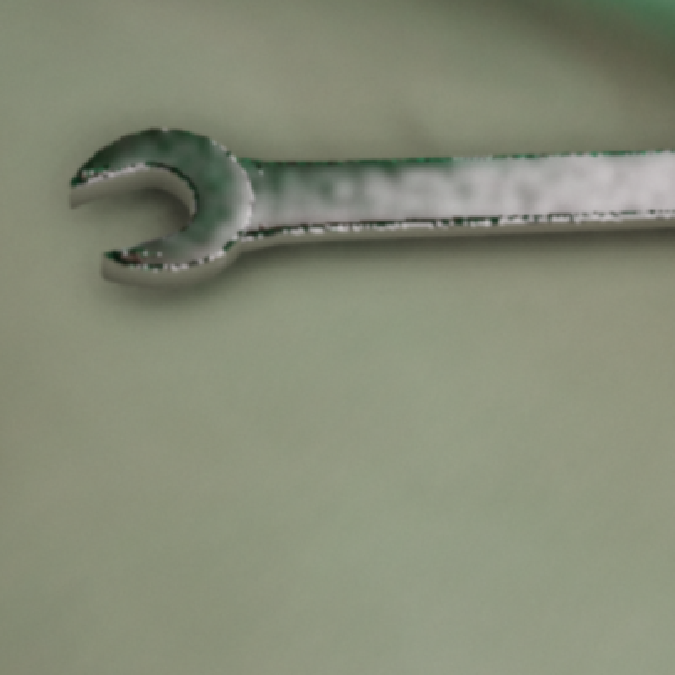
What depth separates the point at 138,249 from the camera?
266 millimetres

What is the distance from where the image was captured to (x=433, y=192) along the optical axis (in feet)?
0.91

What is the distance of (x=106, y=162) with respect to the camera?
27.2 centimetres

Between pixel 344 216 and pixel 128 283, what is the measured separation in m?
0.03

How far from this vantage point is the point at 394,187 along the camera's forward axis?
0.28 meters

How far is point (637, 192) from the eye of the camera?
0.28 meters

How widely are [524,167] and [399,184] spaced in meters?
0.02

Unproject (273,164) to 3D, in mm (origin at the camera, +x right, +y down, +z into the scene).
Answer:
(-9, -24, 277)

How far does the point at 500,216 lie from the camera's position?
0.910 ft

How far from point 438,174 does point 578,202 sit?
0.064 ft

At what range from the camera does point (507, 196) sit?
279 mm

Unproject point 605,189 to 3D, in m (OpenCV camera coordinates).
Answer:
(0.037, -0.020, 0.282)

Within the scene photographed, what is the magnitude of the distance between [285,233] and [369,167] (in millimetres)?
16

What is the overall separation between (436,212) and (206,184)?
0.03 m

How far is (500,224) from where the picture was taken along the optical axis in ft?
0.91

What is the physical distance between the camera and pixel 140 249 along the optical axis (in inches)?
10.46

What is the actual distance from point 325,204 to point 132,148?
0.089ft

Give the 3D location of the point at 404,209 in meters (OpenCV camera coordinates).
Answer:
(0.009, -0.017, 0.276)
